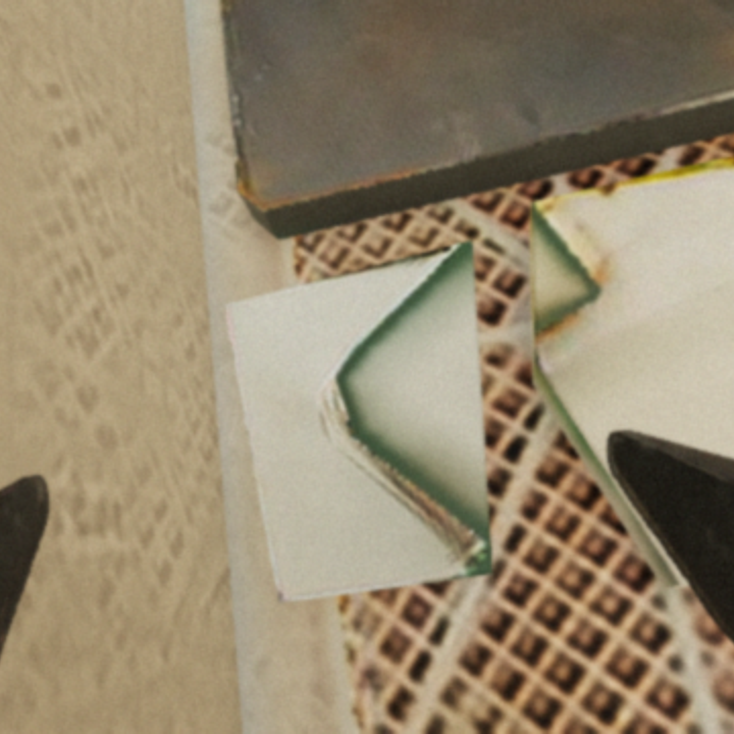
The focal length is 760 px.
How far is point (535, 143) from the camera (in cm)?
27.6
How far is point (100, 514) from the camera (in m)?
0.20
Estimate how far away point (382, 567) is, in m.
0.26
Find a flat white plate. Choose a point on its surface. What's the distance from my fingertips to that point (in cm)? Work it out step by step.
Where the fingertips would meet: pixel (325, 445), depth ≈ 13.7 cm
Flat white plate: pixel (353, 476), depth ≈ 27.3 cm
Ahead = object depth - fingertip depth = 27.3 - 13.7 = 13.6 cm
Right of the fingertips ≈ 1.5 cm
Down from the fingertips ≈ 2.5 cm
Total distance = sqrt(ahead^2 + right^2 + down^2) = sqrt(13.6^2 + 1.5^2 + 2.5^2) = 13.9 cm
